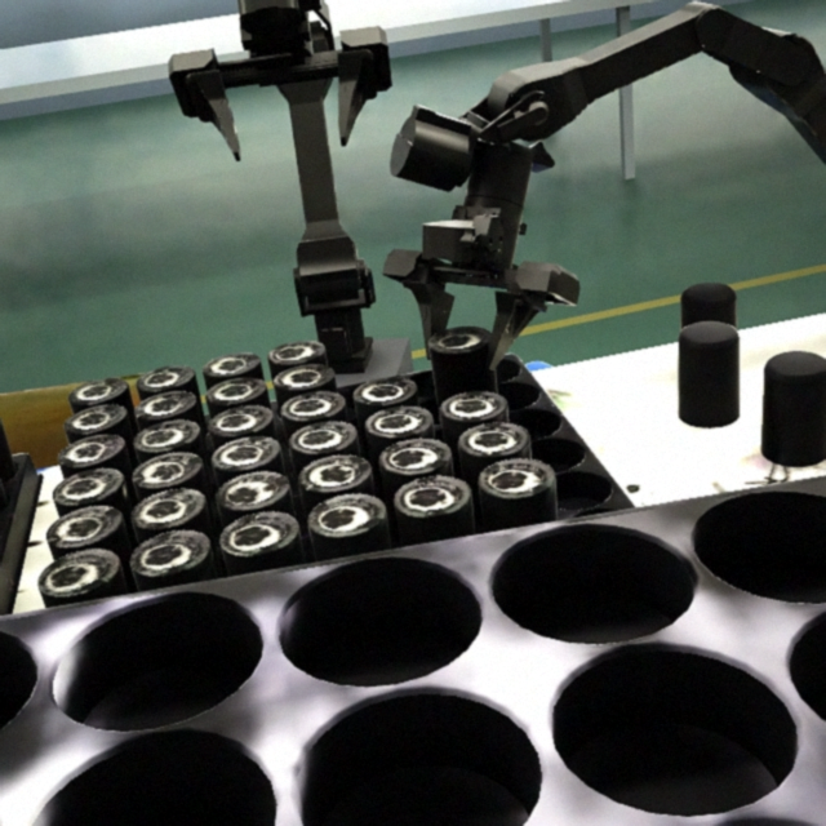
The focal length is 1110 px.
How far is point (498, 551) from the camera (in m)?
0.376
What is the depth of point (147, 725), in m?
0.354
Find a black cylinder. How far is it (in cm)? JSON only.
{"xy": [709, 340], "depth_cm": 107.8}
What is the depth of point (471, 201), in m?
1.043
